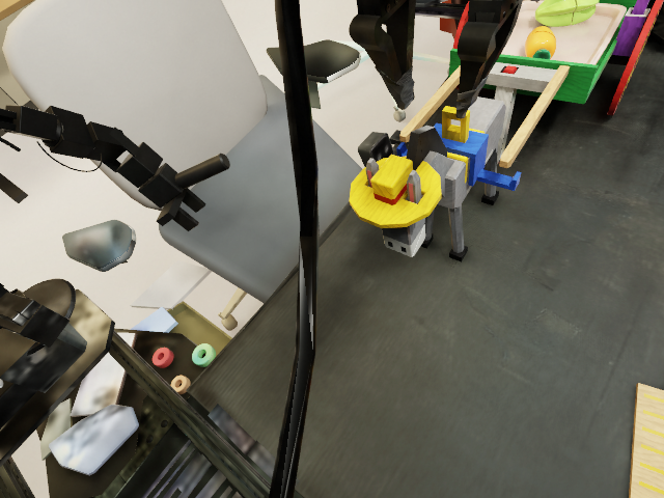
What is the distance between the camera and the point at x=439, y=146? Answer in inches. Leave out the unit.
13.5
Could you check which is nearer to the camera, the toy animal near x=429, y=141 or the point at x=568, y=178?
toy animal near x=429, y=141
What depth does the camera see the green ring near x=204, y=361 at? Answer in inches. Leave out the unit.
25.3
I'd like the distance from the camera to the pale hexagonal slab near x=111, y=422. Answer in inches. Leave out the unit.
24.1
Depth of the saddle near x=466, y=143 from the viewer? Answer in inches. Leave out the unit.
14.7
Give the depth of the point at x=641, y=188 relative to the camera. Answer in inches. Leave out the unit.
18.6
